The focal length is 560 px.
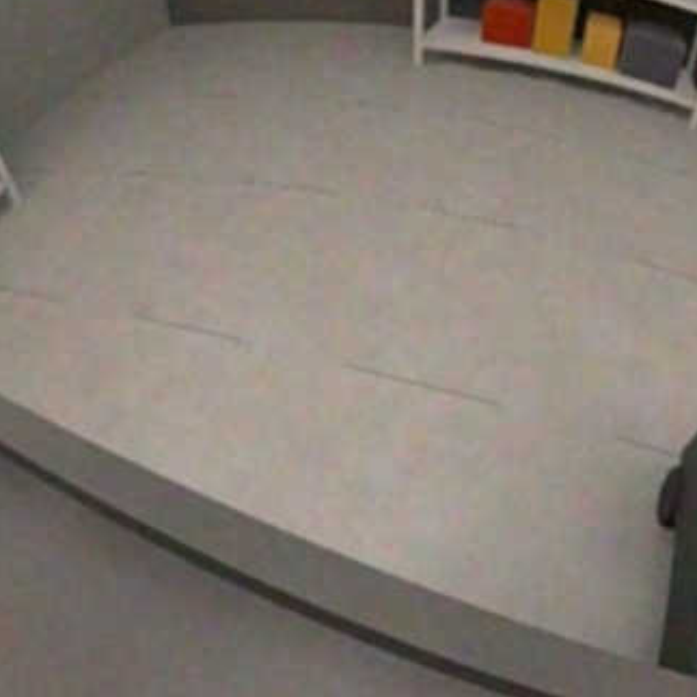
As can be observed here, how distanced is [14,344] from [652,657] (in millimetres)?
1683

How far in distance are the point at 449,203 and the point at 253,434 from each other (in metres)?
0.889

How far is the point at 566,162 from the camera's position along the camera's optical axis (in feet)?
5.654

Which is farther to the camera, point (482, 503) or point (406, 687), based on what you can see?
point (482, 503)

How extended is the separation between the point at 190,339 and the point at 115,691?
1221 millimetres

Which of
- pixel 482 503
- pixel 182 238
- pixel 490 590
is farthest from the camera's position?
pixel 182 238

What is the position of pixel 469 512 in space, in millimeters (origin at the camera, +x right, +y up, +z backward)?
(223, -301, -990)

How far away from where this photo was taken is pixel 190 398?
120.8 centimetres

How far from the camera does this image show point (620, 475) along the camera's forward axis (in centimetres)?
100.9

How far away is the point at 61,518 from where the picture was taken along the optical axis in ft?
0.593

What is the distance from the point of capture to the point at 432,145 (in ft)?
5.916

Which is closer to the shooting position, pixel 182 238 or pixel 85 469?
pixel 85 469

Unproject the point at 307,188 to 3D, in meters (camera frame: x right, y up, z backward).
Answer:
(-0.128, 0.489, -1.676)

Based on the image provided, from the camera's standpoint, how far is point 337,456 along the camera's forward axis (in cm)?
108.8

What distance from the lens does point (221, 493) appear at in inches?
41.54

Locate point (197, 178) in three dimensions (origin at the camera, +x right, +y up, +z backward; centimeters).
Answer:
(-50.1, 57.5, -178.2)

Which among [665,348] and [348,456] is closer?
[348,456]

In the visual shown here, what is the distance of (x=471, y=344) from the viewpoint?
1244mm

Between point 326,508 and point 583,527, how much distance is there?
489 millimetres

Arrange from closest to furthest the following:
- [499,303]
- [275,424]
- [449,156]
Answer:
[275,424], [499,303], [449,156]

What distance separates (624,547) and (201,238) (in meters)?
1.328

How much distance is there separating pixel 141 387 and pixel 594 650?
1248 millimetres

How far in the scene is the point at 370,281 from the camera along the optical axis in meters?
1.392
